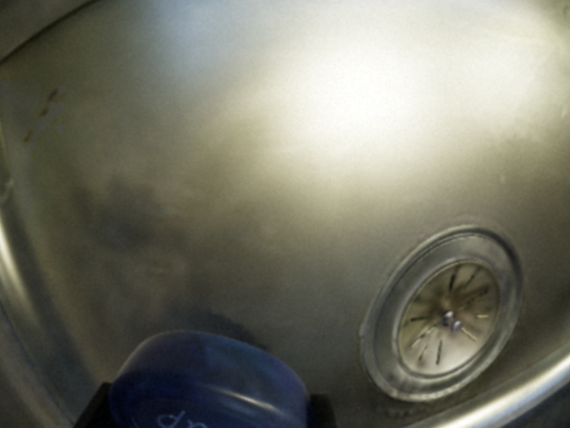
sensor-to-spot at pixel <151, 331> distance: 146 mm
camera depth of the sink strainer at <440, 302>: 168 mm
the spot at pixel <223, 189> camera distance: 137 mm
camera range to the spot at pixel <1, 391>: 92 mm
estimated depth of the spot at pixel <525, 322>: 166 mm
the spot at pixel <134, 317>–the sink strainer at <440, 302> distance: 182 mm
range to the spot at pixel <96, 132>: 126 mm
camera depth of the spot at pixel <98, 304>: 140 mm
